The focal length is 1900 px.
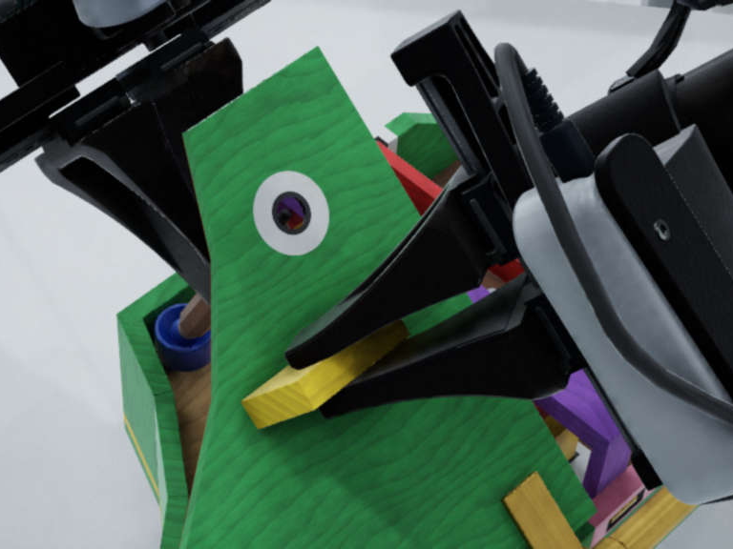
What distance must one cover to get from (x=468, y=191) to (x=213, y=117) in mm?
88

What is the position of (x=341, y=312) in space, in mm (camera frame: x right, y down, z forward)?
(-7, 11, 555)

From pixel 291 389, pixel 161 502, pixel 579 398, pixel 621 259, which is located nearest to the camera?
pixel 621 259

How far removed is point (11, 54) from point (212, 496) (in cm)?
15.0

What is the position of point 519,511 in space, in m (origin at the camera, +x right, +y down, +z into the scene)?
(0.048, 0.075, 0.600)

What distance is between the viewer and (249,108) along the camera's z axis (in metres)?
0.57

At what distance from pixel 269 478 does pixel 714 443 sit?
15.8 centimetres

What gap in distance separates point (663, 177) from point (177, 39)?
211mm

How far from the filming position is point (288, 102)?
0.58m

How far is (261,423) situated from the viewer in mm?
558

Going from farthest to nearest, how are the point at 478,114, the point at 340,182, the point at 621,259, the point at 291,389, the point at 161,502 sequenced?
the point at 161,502 > the point at 340,182 > the point at 291,389 > the point at 478,114 > the point at 621,259

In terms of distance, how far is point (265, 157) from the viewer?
57.3 centimetres

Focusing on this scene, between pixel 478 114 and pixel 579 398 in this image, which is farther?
pixel 579 398

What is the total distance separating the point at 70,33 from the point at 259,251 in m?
0.09

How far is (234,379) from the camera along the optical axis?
559 millimetres

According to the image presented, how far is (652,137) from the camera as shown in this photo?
49.3 cm

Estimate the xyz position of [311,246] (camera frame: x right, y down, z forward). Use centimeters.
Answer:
(-1.7, -0.9, 57.7)

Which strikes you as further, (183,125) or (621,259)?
(183,125)

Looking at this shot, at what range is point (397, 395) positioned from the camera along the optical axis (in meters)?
0.54

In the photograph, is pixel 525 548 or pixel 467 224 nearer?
pixel 467 224

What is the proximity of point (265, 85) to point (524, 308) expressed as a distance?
11.1 cm

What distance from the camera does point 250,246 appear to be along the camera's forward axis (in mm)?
567

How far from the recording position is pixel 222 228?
56.3cm
